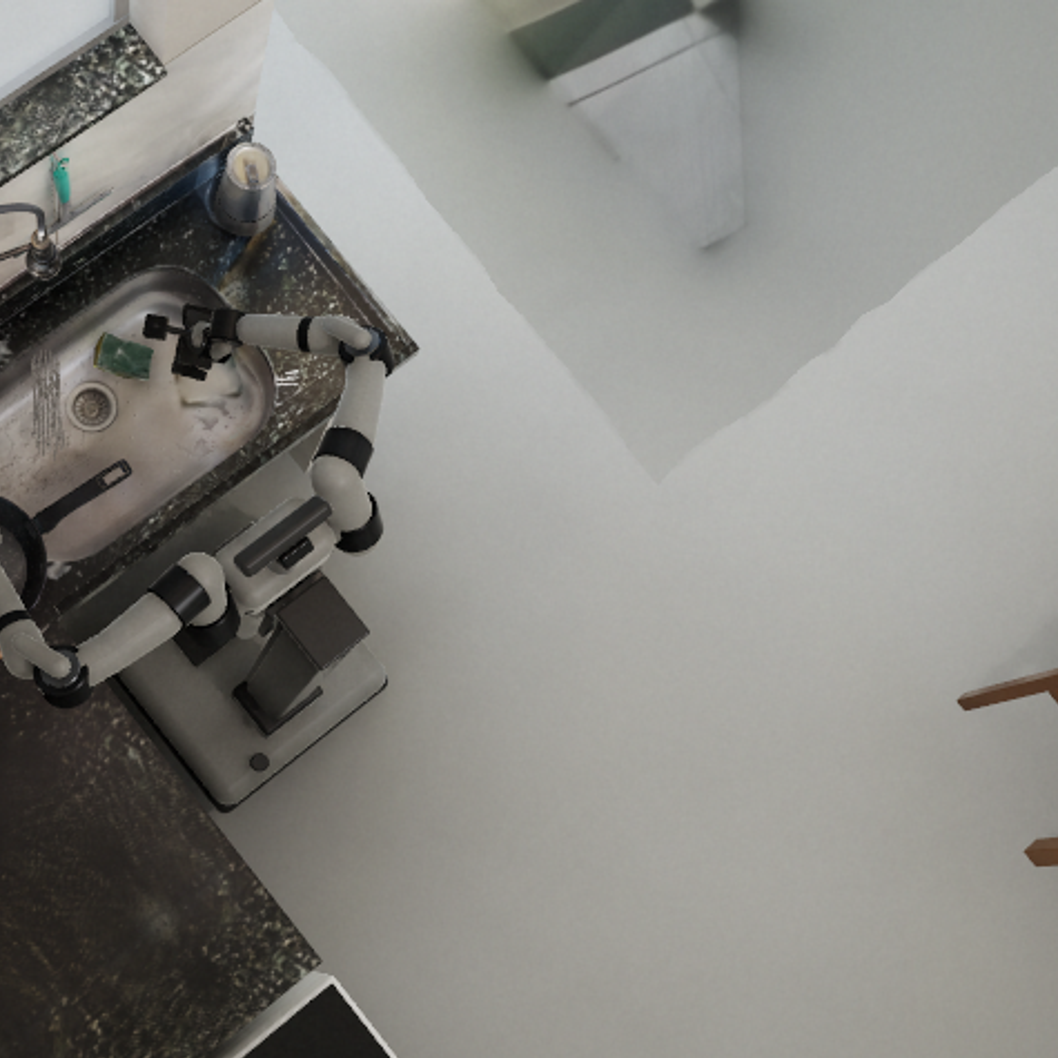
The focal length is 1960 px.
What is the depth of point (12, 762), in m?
3.51
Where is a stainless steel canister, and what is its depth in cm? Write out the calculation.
Location: (243, 206)
Edges: (216, 198), (273, 209)
Size in pixels = sqrt((273 - 216)^2 + (209 - 198)^2) = 58 px
Actual size: about 11.1 cm
Depth = focal length * actual size / size in pixels = 1960 * 11.1 / 58 = 375.1 cm
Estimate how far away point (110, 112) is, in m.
3.14
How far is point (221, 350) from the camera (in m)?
3.49
